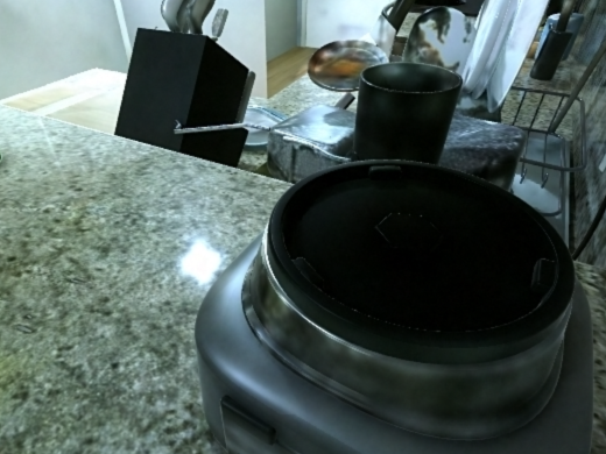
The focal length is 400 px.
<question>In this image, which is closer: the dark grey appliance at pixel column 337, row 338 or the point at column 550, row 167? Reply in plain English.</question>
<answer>The dark grey appliance at pixel column 337, row 338 and the point at column 550, row 167 differ in depth, and the closer of them is the dark grey appliance at pixel column 337, row 338.</answer>
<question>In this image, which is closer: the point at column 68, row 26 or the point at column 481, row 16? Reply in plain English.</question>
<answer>The point at column 68, row 26 and the point at column 481, row 16 differ in depth, and the closer of them is the point at column 481, row 16.</answer>
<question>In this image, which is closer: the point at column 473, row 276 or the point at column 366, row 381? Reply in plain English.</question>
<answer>The point at column 473, row 276 and the point at column 366, row 381 differ in depth, and the closer of them is the point at column 366, row 381.</answer>
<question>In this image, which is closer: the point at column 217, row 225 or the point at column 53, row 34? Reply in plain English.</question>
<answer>The point at column 217, row 225 and the point at column 53, row 34 differ in depth, and the closer of them is the point at column 217, row 225.</answer>
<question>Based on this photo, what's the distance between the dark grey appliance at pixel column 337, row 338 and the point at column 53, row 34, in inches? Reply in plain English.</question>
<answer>From the dark grey appliance at pixel column 337, row 338 to the point at column 53, row 34 it is 102 inches.</answer>
